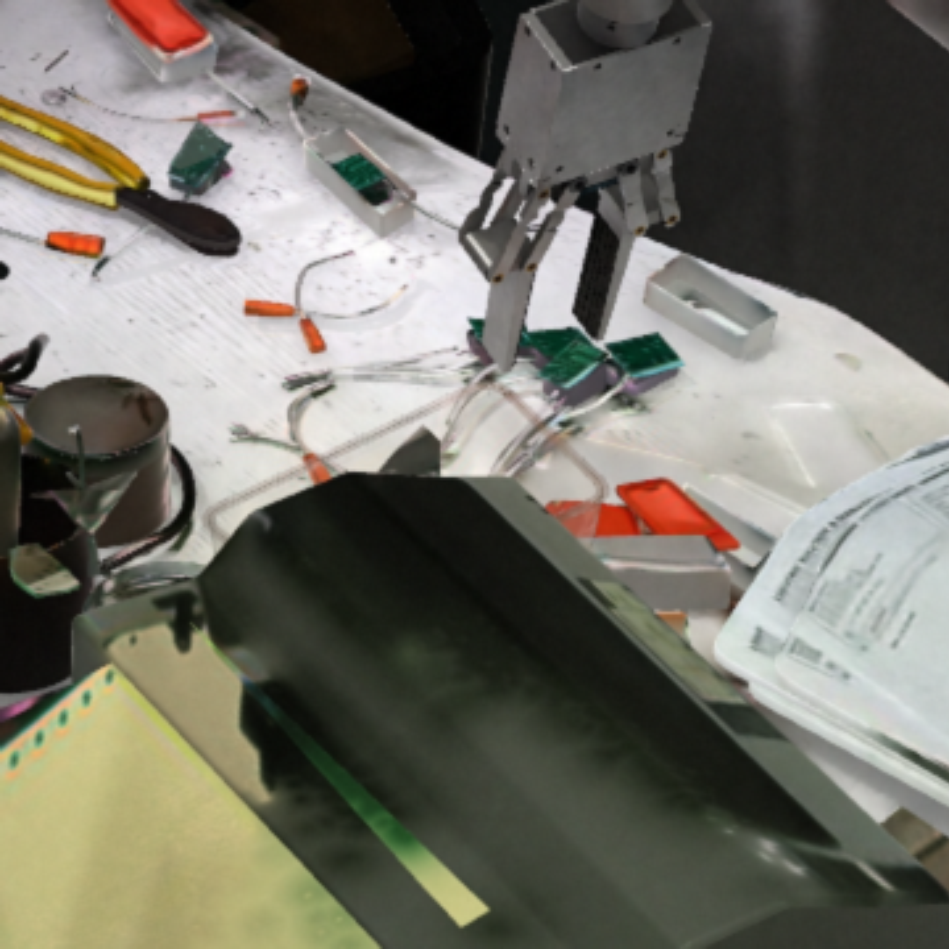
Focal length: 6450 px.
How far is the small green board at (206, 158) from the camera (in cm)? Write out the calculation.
Physical span ≈ 3.4 cm
Edges: (184, 192), (221, 137)
Span in pixels = √((221 − 184)² + (192 − 137)²) = 66 px
Distance from the camera = focal length × physical span ÷ span in pixels = 6450 × 3.4 ÷ 66 = 332.3 cm
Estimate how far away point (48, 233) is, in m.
3.266
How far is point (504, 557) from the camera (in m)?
2.875
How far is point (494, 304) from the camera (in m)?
3.089
